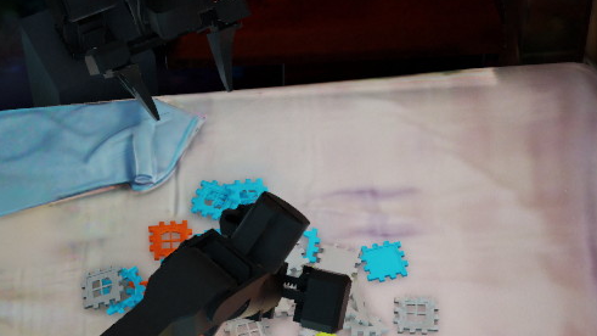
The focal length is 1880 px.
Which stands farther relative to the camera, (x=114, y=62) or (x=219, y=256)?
(x=114, y=62)

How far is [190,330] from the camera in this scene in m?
1.777

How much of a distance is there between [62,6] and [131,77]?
363mm

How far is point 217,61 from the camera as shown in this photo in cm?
214.0

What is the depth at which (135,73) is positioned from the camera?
2.078 metres

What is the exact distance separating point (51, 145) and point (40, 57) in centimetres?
15.6

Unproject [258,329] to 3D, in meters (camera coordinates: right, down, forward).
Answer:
(-0.048, 0.193, 2.257)

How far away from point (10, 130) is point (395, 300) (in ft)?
1.811

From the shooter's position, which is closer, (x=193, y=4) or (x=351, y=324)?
(x=193, y=4)

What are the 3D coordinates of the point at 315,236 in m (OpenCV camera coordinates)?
(0.021, 0.085, 2.333)

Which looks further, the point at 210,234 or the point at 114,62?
the point at 114,62

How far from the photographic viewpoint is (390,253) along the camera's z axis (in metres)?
2.321

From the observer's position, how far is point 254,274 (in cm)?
181.1

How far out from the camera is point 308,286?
6.324 ft

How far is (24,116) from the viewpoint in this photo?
243.9 cm

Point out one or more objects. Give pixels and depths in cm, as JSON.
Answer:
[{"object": "blue solid tile", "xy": [389, 258], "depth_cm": 231.7}, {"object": "grey window tile", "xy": [262, 329], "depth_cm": 225.7}, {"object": "light blue cloth", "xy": [45, 173], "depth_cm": 238.5}]

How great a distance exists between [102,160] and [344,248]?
0.334 metres

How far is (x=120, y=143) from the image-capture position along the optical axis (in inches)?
94.89
